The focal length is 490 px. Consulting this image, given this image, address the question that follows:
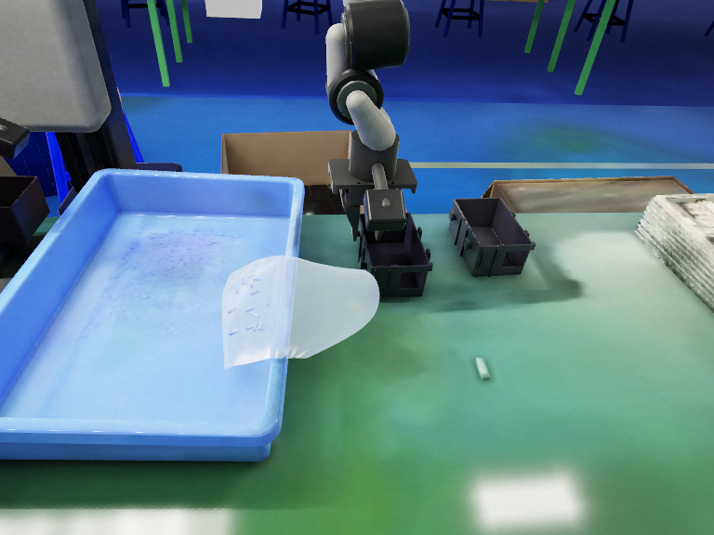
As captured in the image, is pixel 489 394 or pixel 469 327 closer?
pixel 489 394

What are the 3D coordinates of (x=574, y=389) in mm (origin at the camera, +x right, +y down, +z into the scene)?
(247, 139, 557)

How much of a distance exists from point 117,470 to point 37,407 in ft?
0.381

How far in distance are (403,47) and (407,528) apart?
0.448 m

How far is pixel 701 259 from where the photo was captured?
692mm

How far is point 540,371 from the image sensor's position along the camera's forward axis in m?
0.574

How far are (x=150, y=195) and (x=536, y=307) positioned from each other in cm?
58.6

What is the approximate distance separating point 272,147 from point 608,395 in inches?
62.39

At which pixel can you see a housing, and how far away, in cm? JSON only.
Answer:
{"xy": [490, 228], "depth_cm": 79.5}

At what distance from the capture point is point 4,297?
0.504 meters

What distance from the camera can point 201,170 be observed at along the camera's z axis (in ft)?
7.834

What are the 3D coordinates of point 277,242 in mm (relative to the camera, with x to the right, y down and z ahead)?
(-118, -37, 721)

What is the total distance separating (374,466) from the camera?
47.0 cm

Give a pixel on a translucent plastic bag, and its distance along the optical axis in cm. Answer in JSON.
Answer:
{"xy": [314, 309], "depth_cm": 53.1}

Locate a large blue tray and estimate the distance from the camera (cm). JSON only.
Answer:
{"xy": [151, 313], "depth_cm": 59.5}

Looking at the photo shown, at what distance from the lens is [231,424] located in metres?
0.412

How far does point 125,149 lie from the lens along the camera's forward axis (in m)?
0.984

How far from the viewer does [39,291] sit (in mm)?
552

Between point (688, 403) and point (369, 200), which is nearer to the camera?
point (369, 200)

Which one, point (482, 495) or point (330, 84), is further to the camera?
point (330, 84)
